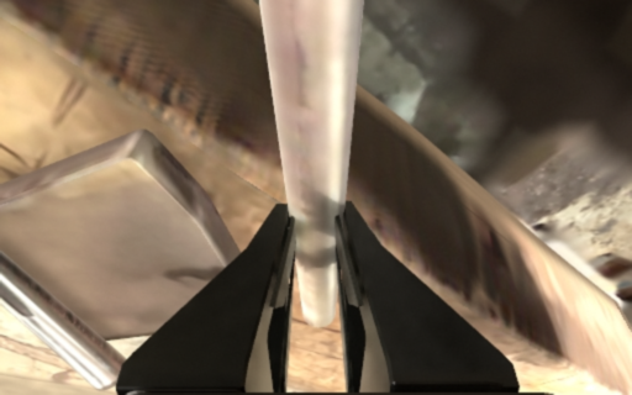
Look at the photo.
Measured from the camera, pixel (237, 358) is seven centimetres away.
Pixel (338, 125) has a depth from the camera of ten centimetres.
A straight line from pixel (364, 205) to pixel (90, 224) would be fourteen centimetres long.
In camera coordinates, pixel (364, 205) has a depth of twenty-six centimetres.
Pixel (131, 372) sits seven centimetres from the camera.
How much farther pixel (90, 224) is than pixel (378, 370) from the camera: twelve centimetres.
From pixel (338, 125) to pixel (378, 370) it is five centimetres.
